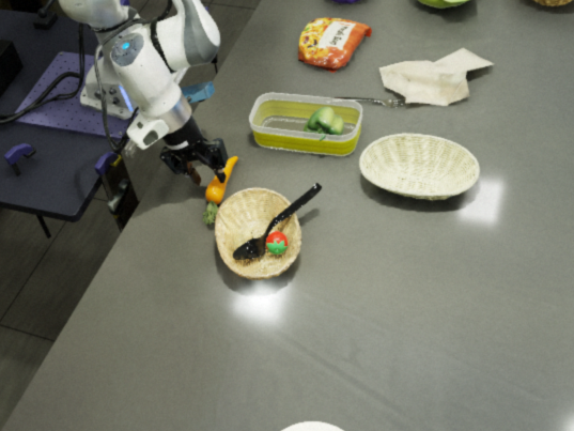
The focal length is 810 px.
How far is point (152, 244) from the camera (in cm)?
166.7
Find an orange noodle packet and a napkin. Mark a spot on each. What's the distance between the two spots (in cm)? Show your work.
Orange noodle packet: at (334, 43), depth ≈ 190.7 cm
Napkin: at (430, 86), depth ≈ 182.1 cm
Gap in the image plane ≈ 23.9 cm
Depth gap = 190.7 − 182.1 = 8.6 cm
Total distance = √(gap in the image plane² + depth gap²) = √(23.9² + 8.6²) = 25.4 cm
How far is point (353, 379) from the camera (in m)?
1.417
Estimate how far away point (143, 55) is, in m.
1.435
